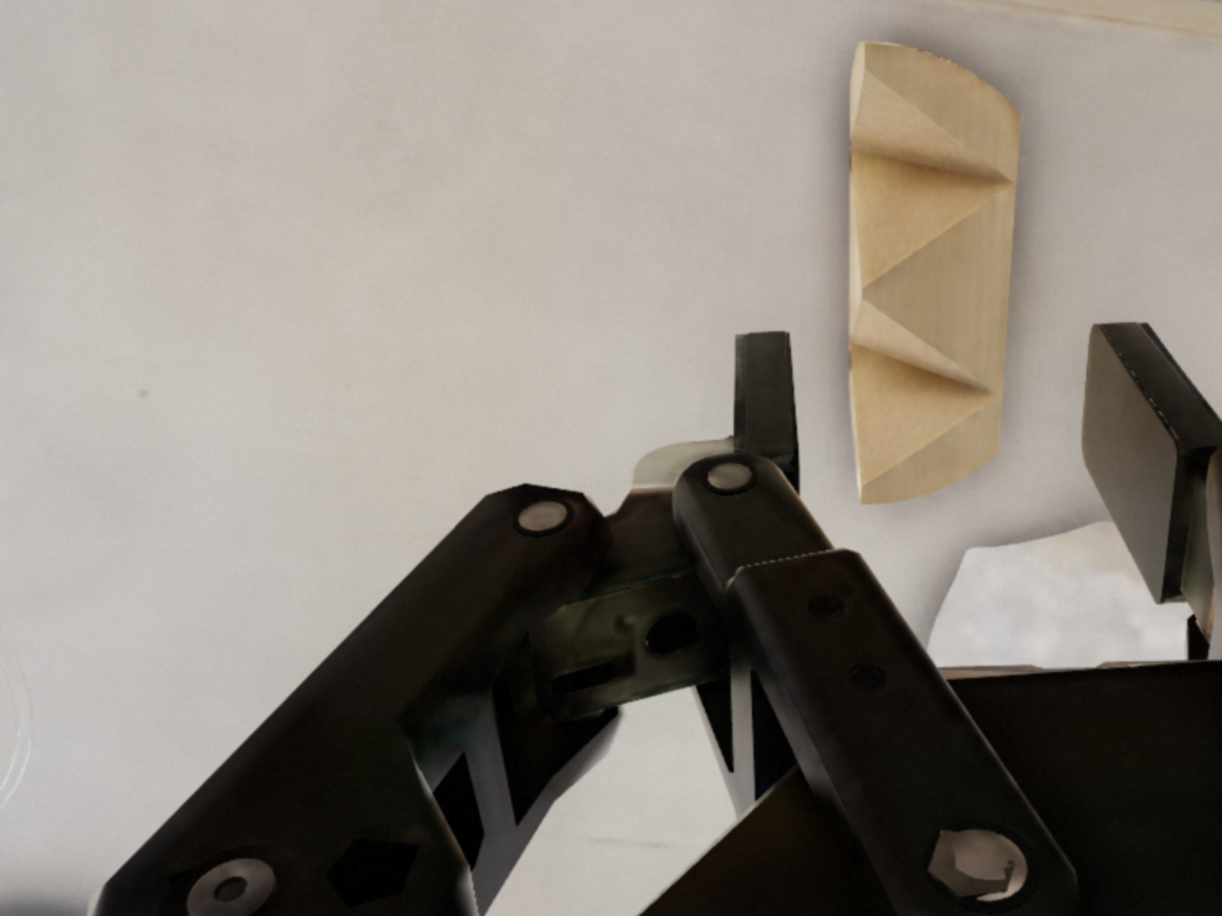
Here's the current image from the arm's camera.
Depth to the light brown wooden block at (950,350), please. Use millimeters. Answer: ~191 mm
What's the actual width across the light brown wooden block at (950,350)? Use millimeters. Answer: ~26 mm
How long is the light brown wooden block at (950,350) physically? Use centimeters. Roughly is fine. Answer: ~7 cm
